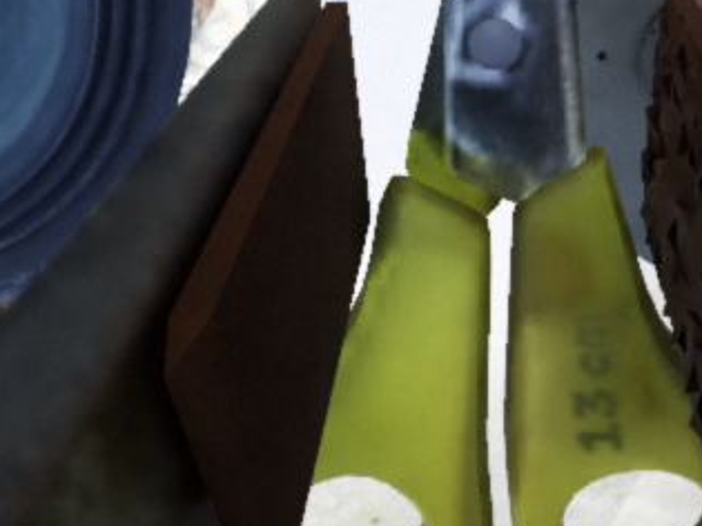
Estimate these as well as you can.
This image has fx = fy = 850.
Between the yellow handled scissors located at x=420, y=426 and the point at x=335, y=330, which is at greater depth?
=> The more distant is the yellow handled scissors located at x=420, y=426.
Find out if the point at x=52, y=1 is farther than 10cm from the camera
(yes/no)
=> Yes.
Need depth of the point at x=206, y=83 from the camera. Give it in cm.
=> 6.2cm, roughly.
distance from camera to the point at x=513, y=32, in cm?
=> Maybe 7.4cm.
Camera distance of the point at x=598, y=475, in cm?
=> The depth is 9.9cm.
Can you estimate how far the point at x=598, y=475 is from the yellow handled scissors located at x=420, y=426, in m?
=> Close to 0.022m.
